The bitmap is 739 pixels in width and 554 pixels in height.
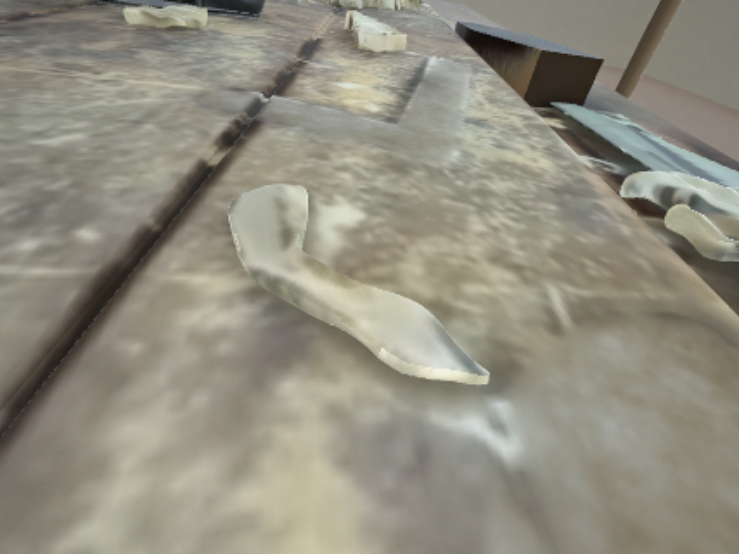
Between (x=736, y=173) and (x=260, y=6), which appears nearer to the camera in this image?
(x=736, y=173)

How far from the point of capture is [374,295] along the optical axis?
0.226 feet

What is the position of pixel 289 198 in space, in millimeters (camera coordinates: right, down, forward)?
(-18, -18, 87)

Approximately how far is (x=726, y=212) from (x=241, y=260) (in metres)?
0.178

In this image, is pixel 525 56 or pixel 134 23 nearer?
pixel 134 23

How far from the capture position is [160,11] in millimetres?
229

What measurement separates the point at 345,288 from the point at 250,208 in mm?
31

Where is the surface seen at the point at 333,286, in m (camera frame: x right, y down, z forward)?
(-0.007, 0.002, 0.068)

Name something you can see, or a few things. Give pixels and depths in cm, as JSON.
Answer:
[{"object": "wood shaving", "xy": [416, 350], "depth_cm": 5.7}]

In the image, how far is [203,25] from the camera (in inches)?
9.31

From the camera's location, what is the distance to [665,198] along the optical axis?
155 millimetres

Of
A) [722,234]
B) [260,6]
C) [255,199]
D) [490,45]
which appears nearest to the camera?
[255,199]

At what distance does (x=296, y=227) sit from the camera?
3.13 inches

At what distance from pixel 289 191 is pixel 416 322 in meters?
0.047

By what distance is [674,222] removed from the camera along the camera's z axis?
133mm

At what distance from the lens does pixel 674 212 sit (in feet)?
0.434

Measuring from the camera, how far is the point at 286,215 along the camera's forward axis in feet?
0.271

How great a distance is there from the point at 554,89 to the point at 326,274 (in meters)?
0.346
